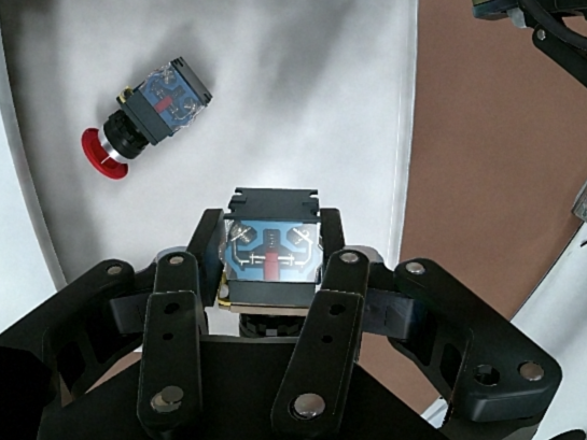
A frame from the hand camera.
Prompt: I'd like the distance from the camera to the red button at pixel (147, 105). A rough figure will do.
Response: Roughly 9 inches.

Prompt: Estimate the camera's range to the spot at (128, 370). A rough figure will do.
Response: 3 inches or so.

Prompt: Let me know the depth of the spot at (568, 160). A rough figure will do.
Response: Estimated at 20 inches.

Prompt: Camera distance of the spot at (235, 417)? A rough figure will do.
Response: The camera is 3 inches from the spot at (235, 417).

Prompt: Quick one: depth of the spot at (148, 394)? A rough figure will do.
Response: Around 3 inches.

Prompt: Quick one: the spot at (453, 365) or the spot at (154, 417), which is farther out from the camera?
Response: The spot at (453, 365) is more distant.

